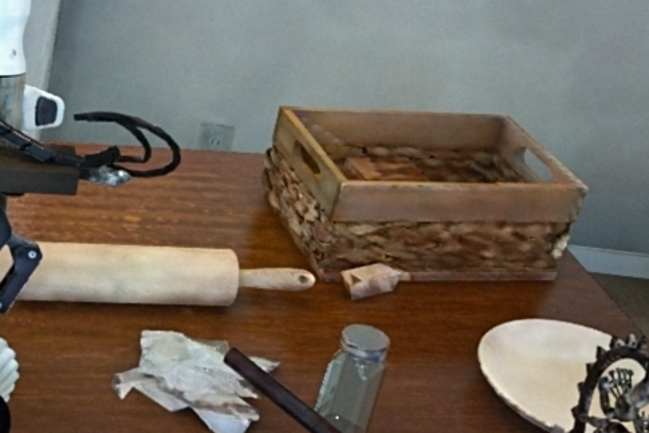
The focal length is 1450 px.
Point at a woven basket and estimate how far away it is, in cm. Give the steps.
Position in the image: (512, 215)
Edges: (265, 191), (581, 204)
Span in the image = √((581 - 265)² + (204 - 191)²) = 316 px
True span ≈ 35.7 cm
Distance from the camera = focal length × true span / span in the image = 1450 × 35.7 / 316 = 163.8 cm
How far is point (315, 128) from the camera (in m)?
1.70
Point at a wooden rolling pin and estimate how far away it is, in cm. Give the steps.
Position in the image: (215, 268)
Edges: (165, 304), (166, 246)
Span in the image = √((166 - 165)² + (304 - 246)²) = 58 px
True span ≈ 5.8 cm
Distance from the camera = focal length × true span / span in the image = 1450 × 5.8 / 58 = 145.0 cm
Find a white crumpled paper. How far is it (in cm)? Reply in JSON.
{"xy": [162, 377], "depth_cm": 132.6}
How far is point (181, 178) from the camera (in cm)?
174.7
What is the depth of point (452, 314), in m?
1.58
